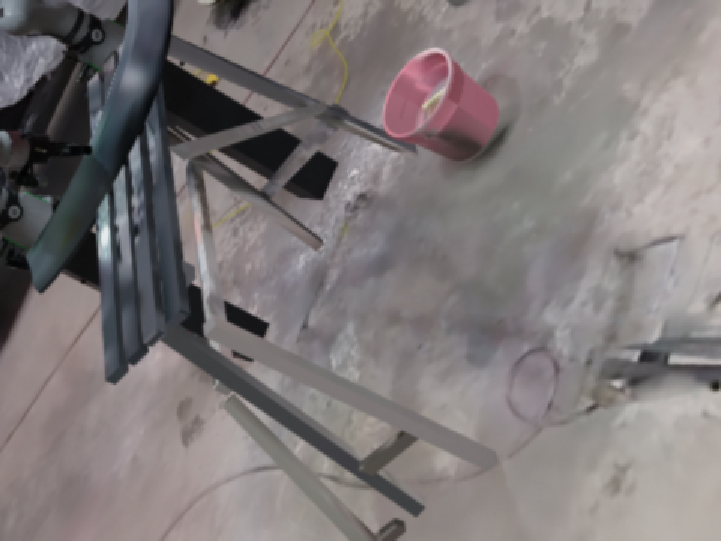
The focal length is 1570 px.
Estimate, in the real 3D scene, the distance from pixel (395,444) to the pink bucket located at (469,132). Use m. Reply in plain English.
Just about 1.02 metres.
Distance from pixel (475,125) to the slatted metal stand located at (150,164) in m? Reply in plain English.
The distance is about 1.02 metres.
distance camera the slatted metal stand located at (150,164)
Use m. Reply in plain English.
I'd say 3.83 metres.
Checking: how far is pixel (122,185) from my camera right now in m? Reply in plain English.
3.90 metres.
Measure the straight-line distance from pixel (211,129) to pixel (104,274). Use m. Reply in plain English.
approx 1.09 metres
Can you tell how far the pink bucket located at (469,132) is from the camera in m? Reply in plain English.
Around 4.39 metres.
